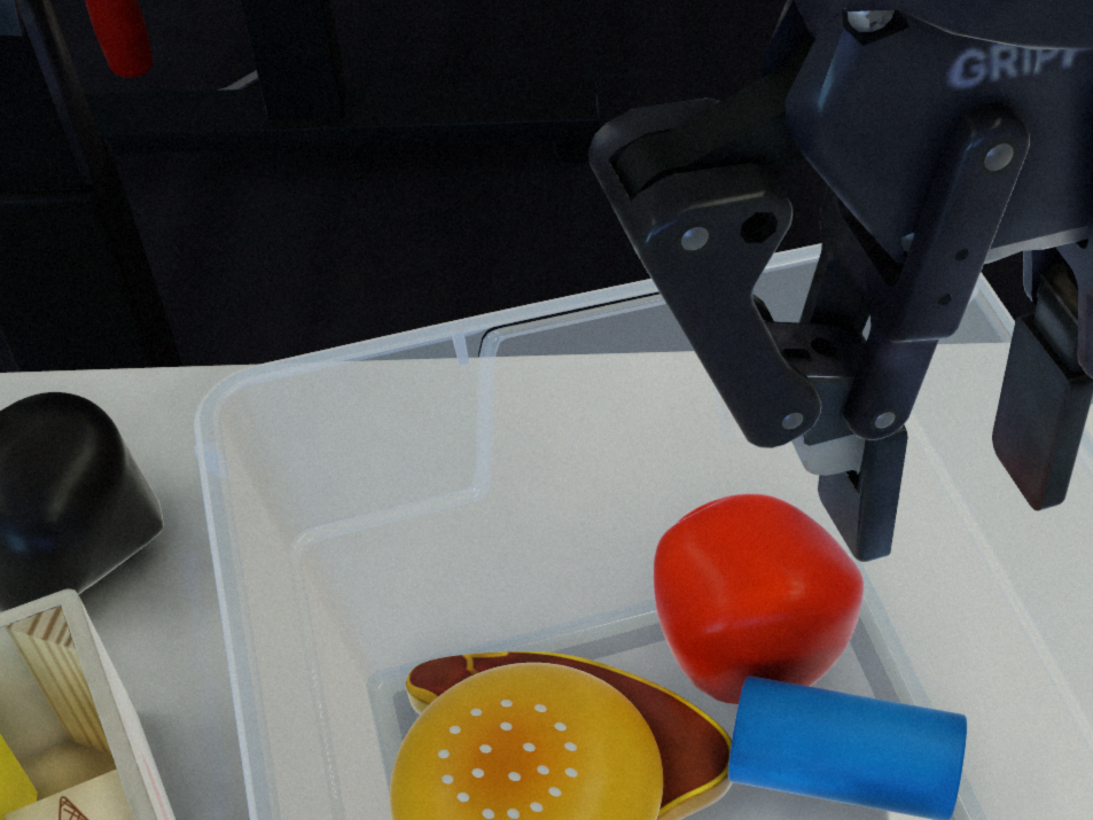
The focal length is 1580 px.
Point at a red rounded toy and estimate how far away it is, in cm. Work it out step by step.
Position in the image: (728, 617)
Edges: (658, 617), (858, 569)
Span in pixels = sqrt((858 - 658)^2 + (617 - 569)^2) = 206 px
Physical span ≈ 5.7 cm
Depth = focal length * physical span / span in pixels = 1580 * 5.7 / 206 = 43.7 cm
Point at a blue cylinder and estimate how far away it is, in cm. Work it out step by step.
Position in the image: (874, 734)
Edges: (734, 728), (962, 769)
Span in pixels = sqrt((962 - 734)^2 + (769 - 728)^2) = 232 px
Physical span ≈ 6.0 cm
Depth = focal length * physical span / span in pixels = 1580 * 6.0 / 232 = 40.9 cm
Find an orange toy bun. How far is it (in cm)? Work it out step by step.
Position in the image: (497, 812)
Edges: (390, 786), (662, 773)
Span in pixels = sqrt((662 - 390)^2 + (786 - 773)^2) = 272 px
Physical span ≈ 7.1 cm
Depth = focal length * physical span / span in pixels = 1580 * 7.1 / 272 = 41.2 cm
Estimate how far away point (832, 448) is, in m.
0.29
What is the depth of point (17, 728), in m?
0.43
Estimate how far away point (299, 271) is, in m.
1.66
